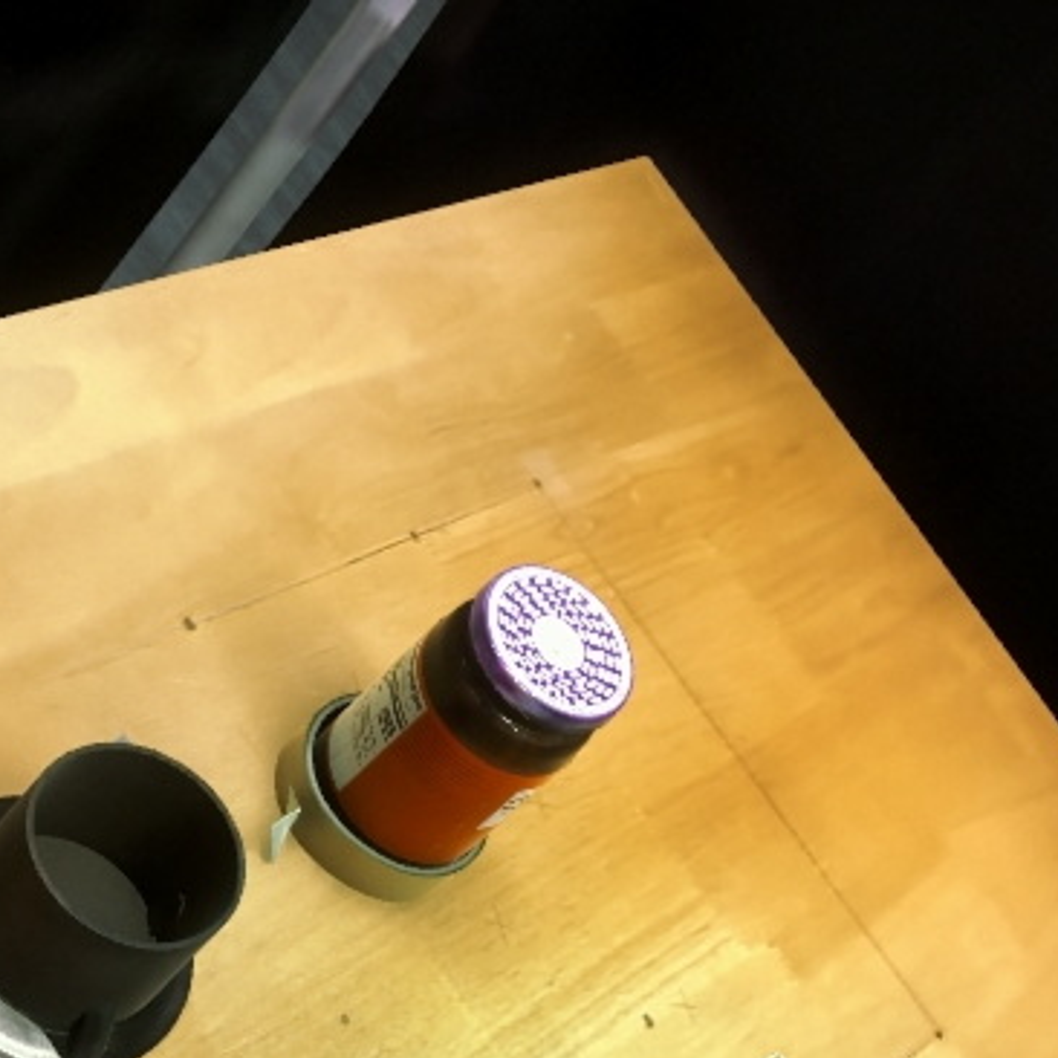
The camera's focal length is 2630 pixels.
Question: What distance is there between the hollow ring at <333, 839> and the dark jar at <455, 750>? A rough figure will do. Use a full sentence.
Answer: From the hollow ring at <333, 839> to the dark jar at <455, 750> it is 3 inches.

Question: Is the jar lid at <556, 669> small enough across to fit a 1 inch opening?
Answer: no

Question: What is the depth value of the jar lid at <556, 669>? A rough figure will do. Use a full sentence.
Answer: Along the camera's viewing axis, the jar lid at <556, 669> is 37 inches out.

